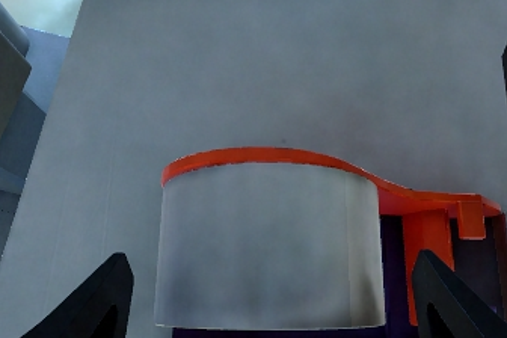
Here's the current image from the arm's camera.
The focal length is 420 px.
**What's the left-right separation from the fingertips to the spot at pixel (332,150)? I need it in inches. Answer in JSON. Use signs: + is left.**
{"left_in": -1.3}

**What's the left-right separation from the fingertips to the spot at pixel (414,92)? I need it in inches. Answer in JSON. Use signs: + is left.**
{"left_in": -3.2}

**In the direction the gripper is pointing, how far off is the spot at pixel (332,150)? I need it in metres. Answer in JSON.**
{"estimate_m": 0.105}

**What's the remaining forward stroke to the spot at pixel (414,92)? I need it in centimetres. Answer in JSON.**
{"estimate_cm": 13.8}

